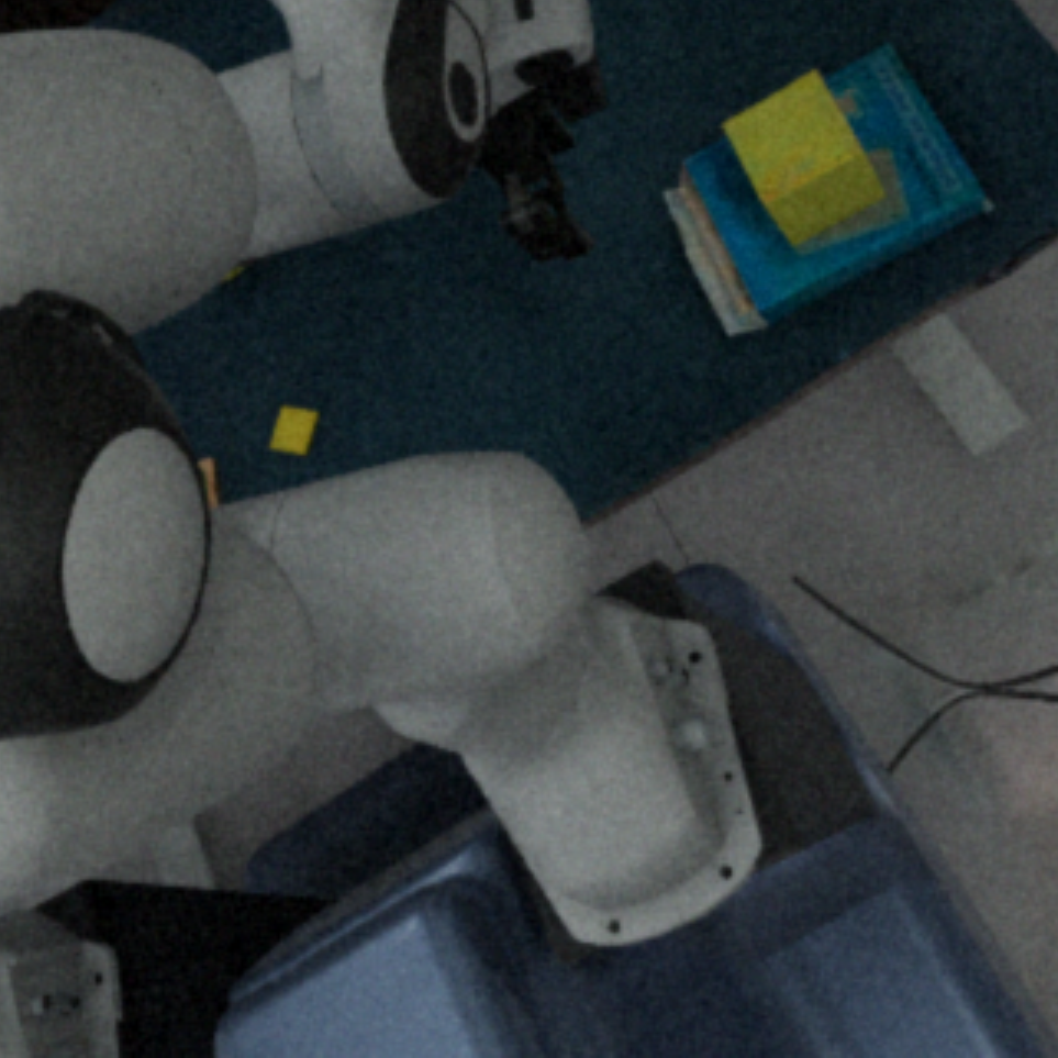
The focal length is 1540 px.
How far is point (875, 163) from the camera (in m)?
1.04
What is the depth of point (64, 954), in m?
1.11
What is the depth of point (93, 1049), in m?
1.10
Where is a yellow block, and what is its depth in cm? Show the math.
Position in the image: (812, 163)
Edges: (767, 97), (838, 220)
Size in the image = √((838 − 767)² + (220 − 97)²) = 142 px
True size ≈ 9.5 cm
Distance = focal length × true size ÷ size in the image = 1540 × 9.5 ÷ 142 = 103.0 cm
